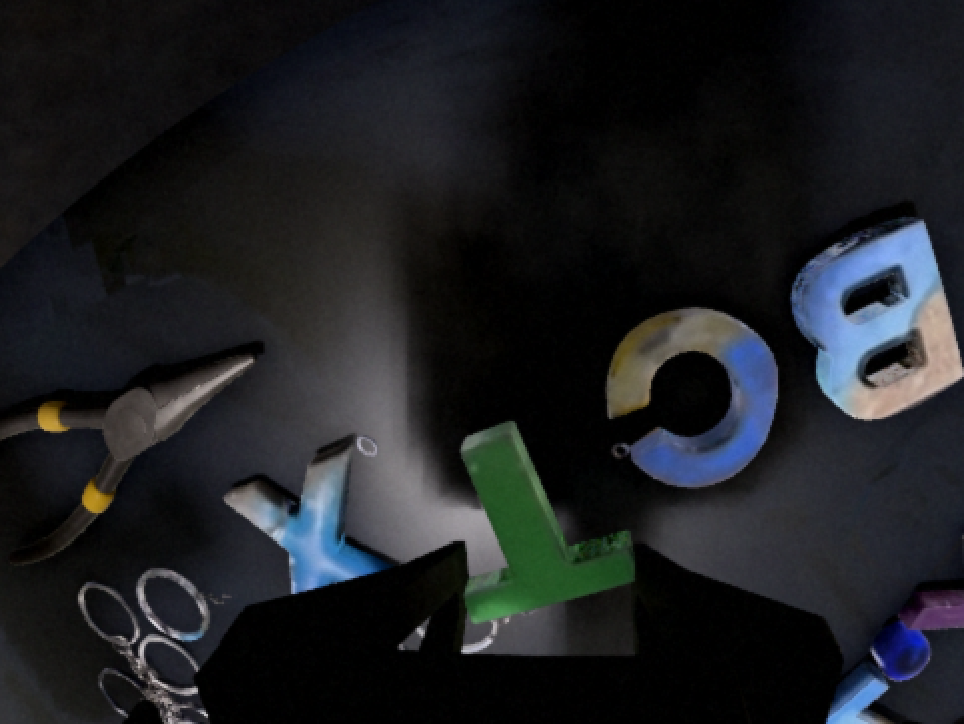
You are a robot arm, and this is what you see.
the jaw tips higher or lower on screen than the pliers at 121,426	lower
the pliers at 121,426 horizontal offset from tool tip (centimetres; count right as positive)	-12.5
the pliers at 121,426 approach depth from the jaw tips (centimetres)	1.2
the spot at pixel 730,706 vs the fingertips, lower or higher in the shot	lower
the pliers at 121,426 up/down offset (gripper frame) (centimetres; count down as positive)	-3.0
